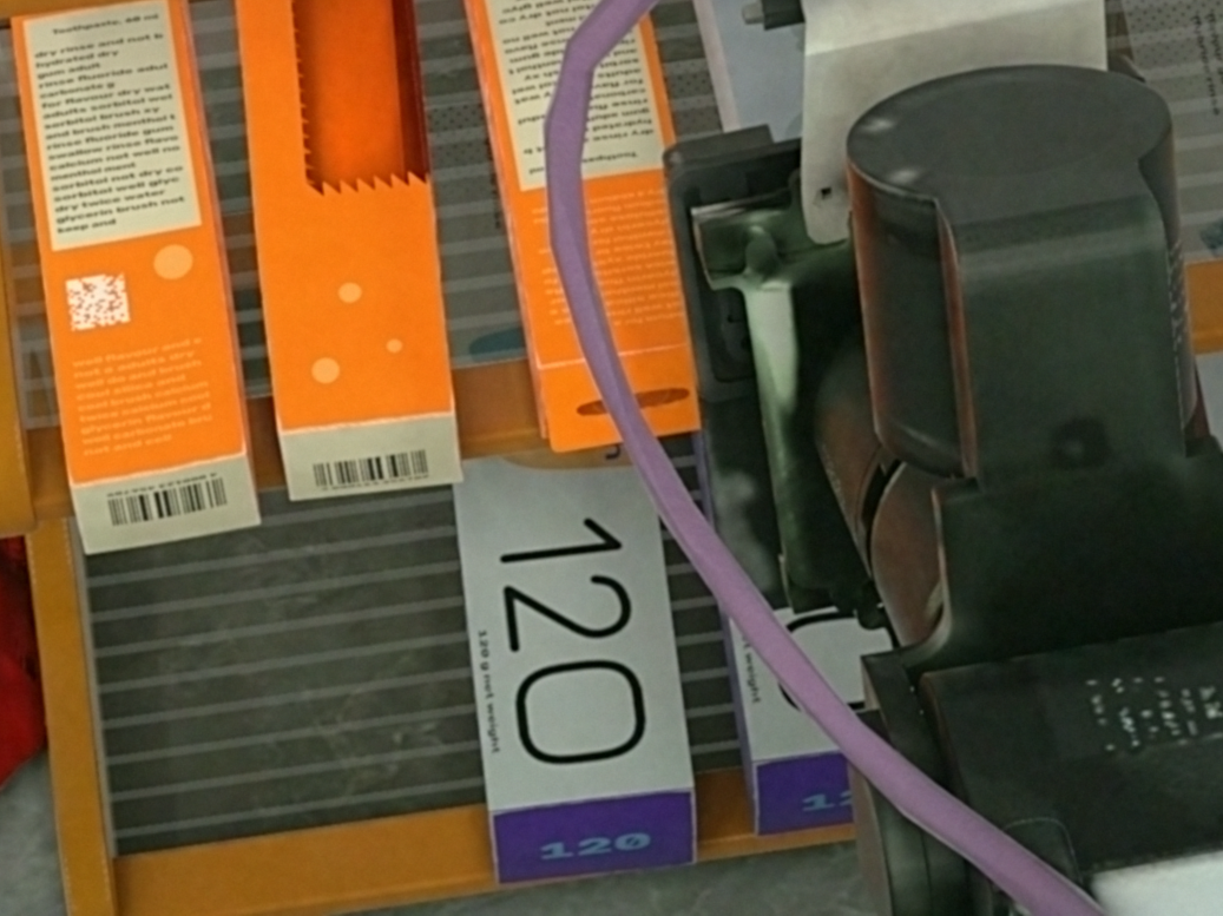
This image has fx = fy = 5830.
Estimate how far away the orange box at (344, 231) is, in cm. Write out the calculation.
Physical size: about 3.8 cm
Edges: (255, 241), (435, 222)
Apparent size = sqrt((435 - 255)^2 + (241 - 222)^2) = 181 px
Distance from the camera = focal length * physical size / apparent size = 5830 * 3.8 / 181 = 122.4 cm
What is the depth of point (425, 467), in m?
1.229
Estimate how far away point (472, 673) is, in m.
1.327
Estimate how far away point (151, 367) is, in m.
1.219
